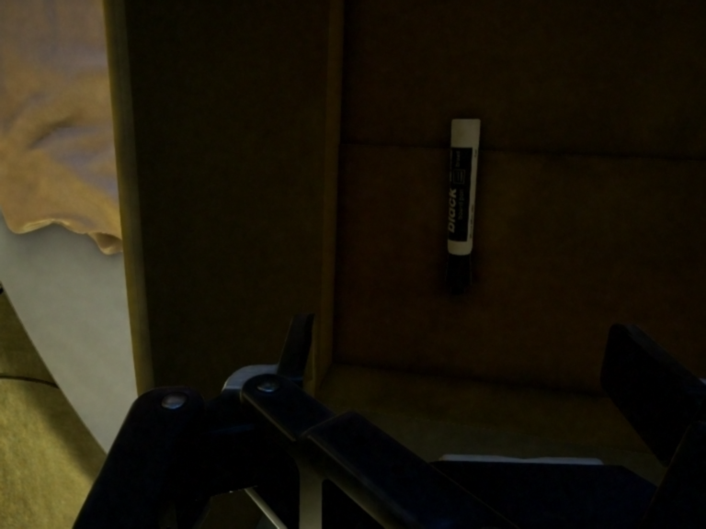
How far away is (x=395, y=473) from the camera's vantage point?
0.279ft

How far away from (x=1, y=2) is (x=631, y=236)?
19.36 inches

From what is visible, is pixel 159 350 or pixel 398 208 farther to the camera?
pixel 398 208

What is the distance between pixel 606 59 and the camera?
0.336 m

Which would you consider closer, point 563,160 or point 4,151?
point 563,160

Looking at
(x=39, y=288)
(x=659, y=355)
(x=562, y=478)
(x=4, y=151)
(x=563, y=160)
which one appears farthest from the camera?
(x=39, y=288)

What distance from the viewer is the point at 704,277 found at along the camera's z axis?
1.173 ft

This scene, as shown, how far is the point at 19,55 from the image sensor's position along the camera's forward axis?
408 millimetres

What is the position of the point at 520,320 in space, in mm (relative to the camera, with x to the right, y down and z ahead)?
(124, 42, 391)

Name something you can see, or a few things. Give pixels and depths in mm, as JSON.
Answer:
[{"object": "marker", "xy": [464, 175], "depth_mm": 354}]

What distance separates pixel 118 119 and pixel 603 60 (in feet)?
1.020

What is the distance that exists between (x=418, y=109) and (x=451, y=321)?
6.19 inches

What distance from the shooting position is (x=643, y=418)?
136 millimetres

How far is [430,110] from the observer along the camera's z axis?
366 millimetres

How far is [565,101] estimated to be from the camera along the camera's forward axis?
0.348m

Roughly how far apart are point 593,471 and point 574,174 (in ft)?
0.980

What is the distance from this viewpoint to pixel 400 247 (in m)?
0.394

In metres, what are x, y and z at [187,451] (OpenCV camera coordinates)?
(-0.032, 0.036, 0.104)
